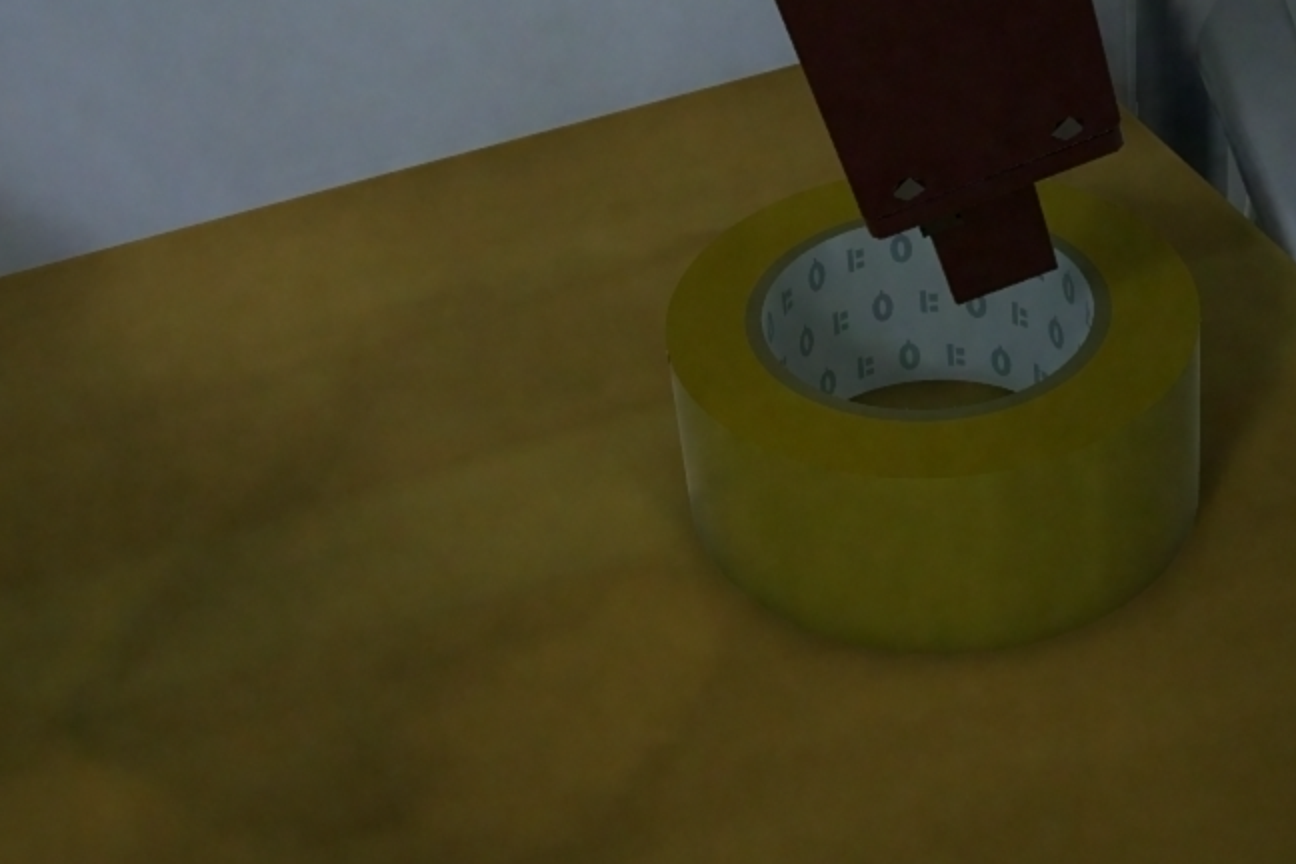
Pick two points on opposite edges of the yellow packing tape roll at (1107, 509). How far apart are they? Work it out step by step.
True size ~ 11.5 cm
Edge pixels: (678, 416), (1200, 416)
Size in pixels = 1200 - 678 = 522 px
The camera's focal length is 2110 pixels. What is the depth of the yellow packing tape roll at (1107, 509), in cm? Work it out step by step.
Distance = focal length * true size / size in pixels = 2110 * 11.5 / 522 = 46.5 cm
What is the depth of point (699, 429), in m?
0.485
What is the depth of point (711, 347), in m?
0.497
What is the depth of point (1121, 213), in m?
0.514
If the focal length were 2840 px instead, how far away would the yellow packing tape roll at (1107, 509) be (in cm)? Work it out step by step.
Distance = focal length * true size / size in pixels = 2840 * 11.5 / 522 = 62.6 cm
